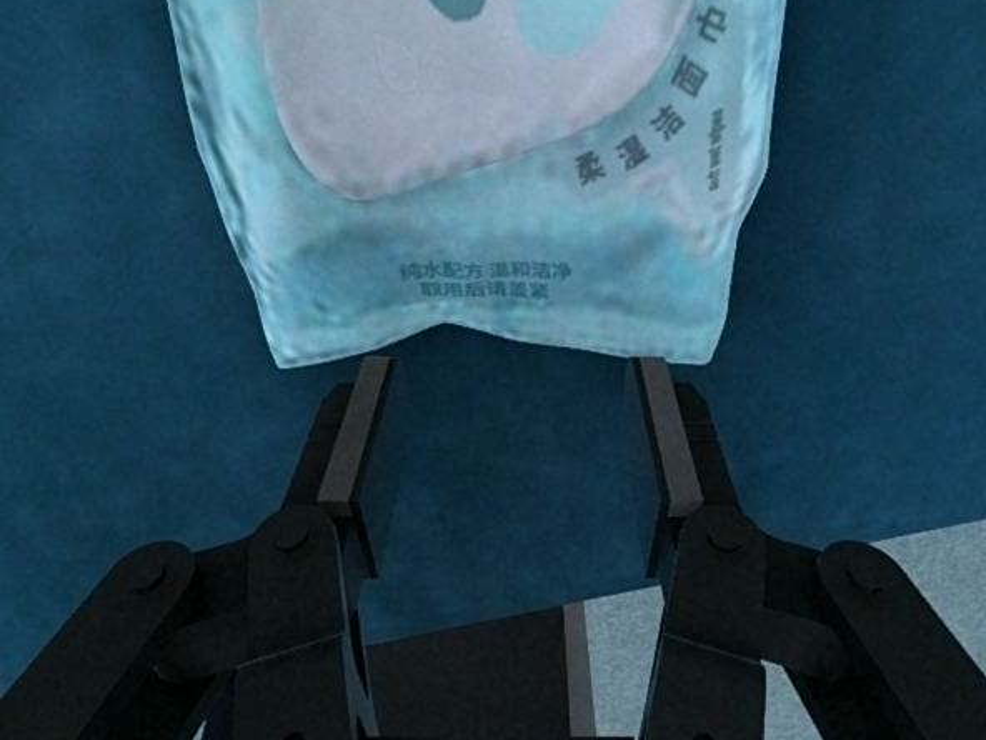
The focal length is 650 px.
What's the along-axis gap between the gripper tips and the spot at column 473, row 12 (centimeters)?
Around 2.2 cm
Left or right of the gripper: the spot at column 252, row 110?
Left
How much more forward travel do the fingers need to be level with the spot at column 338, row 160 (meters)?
Around 0.016 m
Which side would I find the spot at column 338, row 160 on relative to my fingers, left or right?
Left
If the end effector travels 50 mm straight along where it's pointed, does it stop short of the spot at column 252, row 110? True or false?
False
